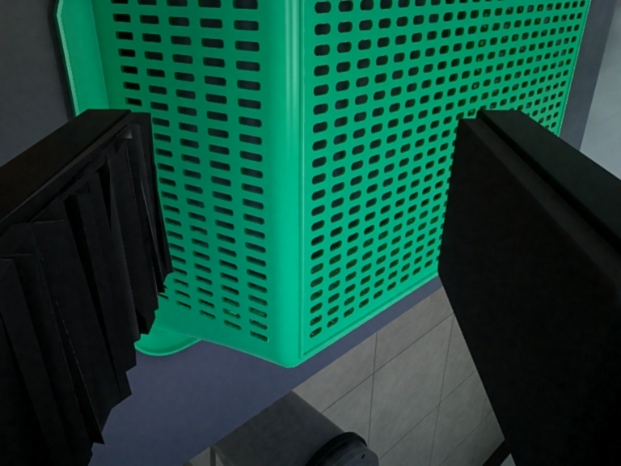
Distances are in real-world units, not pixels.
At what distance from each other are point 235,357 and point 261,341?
13.3 cm

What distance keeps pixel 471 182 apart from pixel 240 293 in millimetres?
186

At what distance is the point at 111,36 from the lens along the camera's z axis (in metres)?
0.23

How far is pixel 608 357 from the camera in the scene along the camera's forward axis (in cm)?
4.0

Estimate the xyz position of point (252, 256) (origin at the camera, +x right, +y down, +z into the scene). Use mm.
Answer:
(-25, 10, 231)

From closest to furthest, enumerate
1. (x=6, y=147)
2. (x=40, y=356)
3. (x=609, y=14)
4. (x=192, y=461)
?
(x=40, y=356) < (x=6, y=147) < (x=609, y=14) < (x=192, y=461)

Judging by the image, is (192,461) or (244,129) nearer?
(244,129)

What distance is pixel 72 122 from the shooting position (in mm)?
71

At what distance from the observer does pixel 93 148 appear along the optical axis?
6.1 cm

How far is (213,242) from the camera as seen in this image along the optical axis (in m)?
0.24

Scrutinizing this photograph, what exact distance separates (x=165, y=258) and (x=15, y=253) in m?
0.04

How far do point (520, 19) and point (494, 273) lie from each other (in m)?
0.28

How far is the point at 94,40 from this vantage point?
9.16 inches

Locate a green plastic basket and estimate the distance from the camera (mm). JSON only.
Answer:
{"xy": [400, 247], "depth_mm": 284}

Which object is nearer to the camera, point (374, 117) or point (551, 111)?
point (374, 117)

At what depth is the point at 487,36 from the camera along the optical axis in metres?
0.27

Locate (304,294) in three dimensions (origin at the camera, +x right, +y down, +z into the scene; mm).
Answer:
(-3, 28, 237)

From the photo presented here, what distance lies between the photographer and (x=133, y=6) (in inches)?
8.42
